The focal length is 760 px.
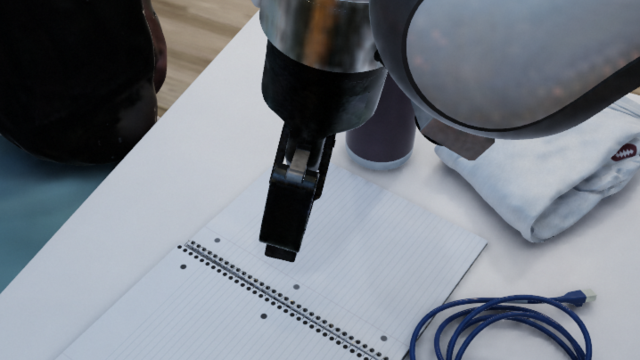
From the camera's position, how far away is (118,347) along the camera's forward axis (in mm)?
743

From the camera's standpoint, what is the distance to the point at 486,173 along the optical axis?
34.42 inches

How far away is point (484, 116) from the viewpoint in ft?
0.949

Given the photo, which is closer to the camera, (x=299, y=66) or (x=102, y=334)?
(x=299, y=66)

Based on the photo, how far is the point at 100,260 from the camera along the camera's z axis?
0.828m

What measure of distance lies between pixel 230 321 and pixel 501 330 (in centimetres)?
27.4

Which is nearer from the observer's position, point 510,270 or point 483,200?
point 510,270

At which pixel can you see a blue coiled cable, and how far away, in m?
(521, 313), 0.738 m

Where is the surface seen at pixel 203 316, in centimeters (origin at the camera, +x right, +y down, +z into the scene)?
(-11.8, 13.9, 77.1)

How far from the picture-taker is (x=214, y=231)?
0.854 m

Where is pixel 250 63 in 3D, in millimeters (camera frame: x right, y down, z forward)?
(-99, -166, 1087)

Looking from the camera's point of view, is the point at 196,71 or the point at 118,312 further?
the point at 196,71

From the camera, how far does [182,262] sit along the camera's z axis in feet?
2.688

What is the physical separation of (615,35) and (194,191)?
696mm

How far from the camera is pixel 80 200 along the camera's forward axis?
4.142ft

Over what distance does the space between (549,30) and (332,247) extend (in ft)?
1.969

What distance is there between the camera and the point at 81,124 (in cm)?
120.6

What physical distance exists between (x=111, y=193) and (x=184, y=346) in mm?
242
